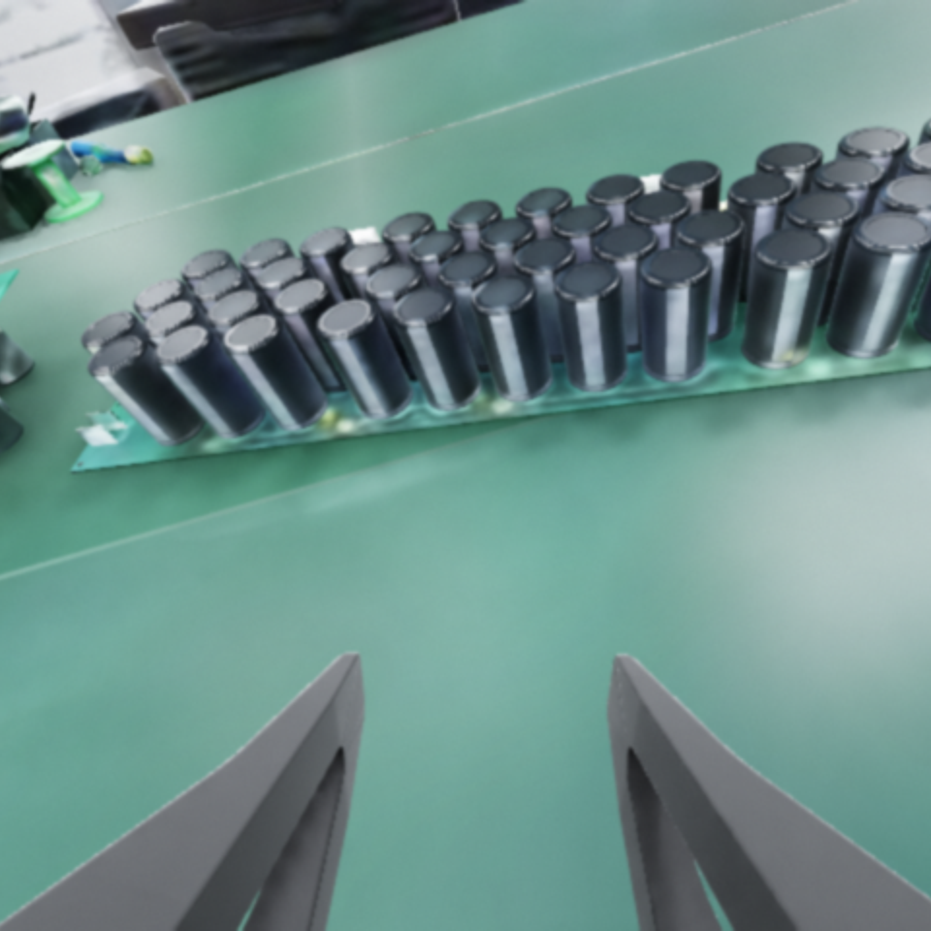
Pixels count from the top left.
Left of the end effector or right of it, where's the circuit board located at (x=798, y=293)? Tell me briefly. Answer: Right, that's it.
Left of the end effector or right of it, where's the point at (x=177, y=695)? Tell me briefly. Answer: Left, that's it.
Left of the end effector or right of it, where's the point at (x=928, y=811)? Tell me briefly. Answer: Right, that's it.
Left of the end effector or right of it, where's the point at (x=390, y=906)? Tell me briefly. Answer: Left, that's it.
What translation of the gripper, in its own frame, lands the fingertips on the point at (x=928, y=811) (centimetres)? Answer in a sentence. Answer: Shift 14 centimetres right, 10 centimetres down and 4 centimetres forward.
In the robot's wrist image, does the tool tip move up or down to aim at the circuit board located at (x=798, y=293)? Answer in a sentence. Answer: I'd say up.
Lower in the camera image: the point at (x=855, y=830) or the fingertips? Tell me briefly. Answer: In the camera image, the point at (x=855, y=830) appears lower than the fingertips.
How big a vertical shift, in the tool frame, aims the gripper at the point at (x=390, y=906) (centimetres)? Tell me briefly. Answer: Around 14 centimetres down, I think.
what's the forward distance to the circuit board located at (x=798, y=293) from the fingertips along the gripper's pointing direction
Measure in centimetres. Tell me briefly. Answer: About 20 centimetres, forward only.
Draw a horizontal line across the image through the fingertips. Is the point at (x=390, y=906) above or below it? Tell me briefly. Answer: In the image, the point at (x=390, y=906) is below the fingertips.
